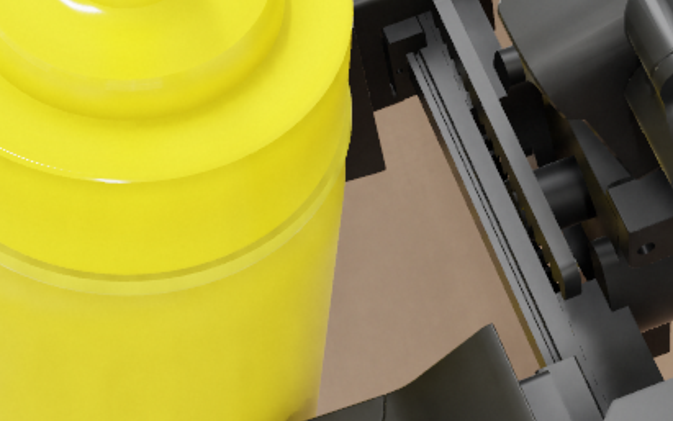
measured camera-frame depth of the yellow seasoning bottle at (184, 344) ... 273 mm
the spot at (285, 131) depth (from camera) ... 247 mm
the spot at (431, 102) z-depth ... 347 mm
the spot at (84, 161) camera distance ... 241 mm
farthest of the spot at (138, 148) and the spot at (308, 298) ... the spot at (308, 298)
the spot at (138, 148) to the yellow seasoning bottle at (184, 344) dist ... 41 mm
